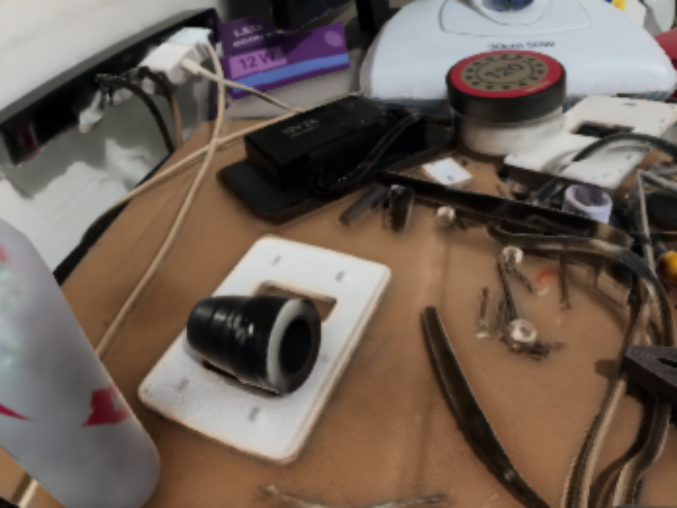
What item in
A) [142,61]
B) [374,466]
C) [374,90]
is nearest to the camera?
[374,466]

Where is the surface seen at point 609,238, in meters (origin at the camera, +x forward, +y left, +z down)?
(0.243, -0.140, -0.008)

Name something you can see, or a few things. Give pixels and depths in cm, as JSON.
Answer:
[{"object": "white bottle", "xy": [96, 462], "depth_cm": 14.8}]

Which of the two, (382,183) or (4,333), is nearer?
(4,333)

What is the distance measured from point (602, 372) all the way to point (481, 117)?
0.18 metres

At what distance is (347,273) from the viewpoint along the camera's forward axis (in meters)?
0.26

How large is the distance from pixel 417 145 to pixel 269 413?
22.1 cm

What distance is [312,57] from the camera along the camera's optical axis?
0.49 metres

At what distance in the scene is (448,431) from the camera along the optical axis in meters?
0.20

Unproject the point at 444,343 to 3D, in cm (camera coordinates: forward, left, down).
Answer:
(21.9, -4.6, 3.9)

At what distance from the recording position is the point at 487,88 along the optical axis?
0.32m

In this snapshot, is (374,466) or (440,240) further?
(440,240)

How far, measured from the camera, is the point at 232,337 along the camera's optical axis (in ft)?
0.63

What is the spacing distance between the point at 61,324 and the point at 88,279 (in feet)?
0.56

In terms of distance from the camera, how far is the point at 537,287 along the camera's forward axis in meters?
0.24

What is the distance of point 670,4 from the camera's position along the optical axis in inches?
22.06

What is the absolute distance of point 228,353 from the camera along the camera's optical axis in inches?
7.66

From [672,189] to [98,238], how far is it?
1.208 feet
